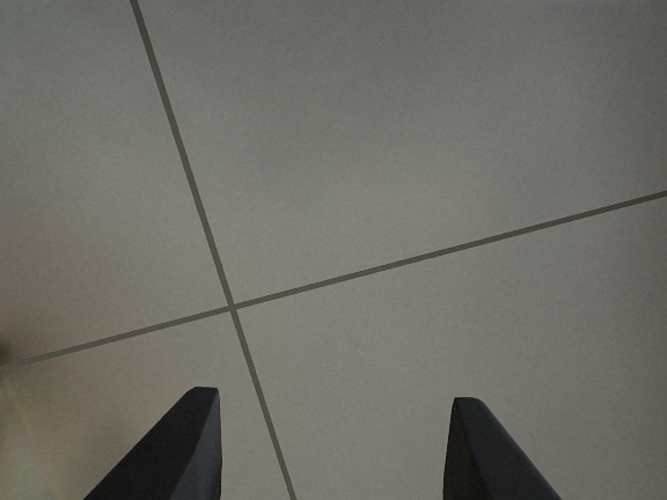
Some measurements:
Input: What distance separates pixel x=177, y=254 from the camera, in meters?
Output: 0.964 m.
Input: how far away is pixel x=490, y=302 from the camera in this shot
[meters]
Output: 1.026 m.
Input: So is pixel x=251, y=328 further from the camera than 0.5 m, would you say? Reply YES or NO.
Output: YES.
